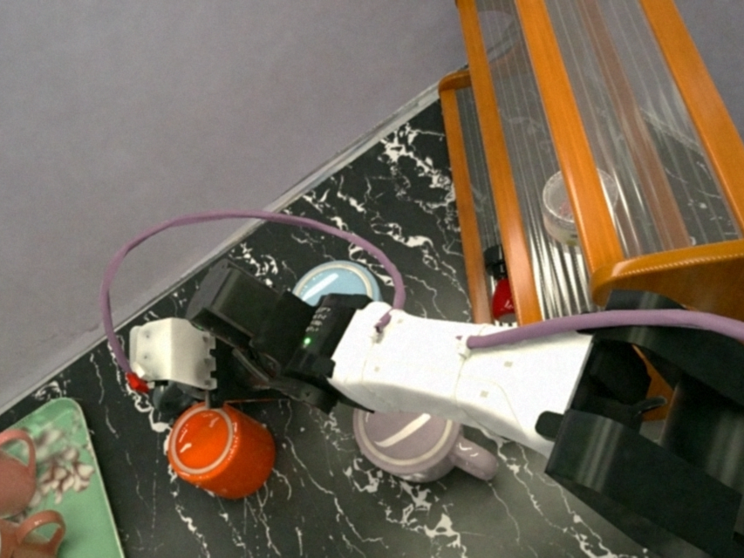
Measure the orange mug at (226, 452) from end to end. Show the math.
Real size ≈ 12.2 cm
Endpoints: (168, 423), (269, 474)
Size in the image = sqrt((269 - 168)^2 + (474 - 423)^2) = 113 px
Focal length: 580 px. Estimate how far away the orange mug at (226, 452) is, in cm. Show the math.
Depth = focal length * real size / size in the image = 580 * 12.2 / 113 = 62.6 cm
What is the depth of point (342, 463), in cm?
63.0
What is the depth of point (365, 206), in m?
0.79
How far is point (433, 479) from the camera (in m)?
0.59
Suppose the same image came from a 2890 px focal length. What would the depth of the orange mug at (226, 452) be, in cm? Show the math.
Depth = focal length * real size / size in the image = 2890 * 12.2 / 113 = 312.0 cm
